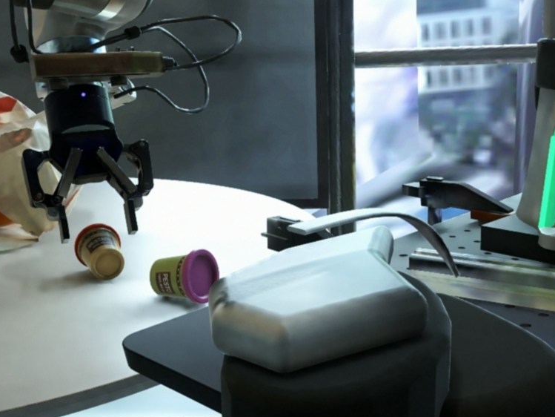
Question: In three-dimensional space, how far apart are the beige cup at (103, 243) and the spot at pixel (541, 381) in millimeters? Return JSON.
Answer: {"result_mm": 569}

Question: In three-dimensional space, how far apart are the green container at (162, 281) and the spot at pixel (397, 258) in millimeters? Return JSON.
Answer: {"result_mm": 236}

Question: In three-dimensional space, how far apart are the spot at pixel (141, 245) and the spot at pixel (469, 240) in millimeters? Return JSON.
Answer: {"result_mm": 431}

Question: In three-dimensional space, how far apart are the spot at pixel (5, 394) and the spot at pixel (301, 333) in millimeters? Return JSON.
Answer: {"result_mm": 356}

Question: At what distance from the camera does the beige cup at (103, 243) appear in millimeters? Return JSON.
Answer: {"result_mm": 876}

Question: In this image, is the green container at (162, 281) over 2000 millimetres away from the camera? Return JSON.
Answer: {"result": false}

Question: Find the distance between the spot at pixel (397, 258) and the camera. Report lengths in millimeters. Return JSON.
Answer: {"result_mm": 700}

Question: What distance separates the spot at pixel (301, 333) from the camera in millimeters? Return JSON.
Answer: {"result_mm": 338}

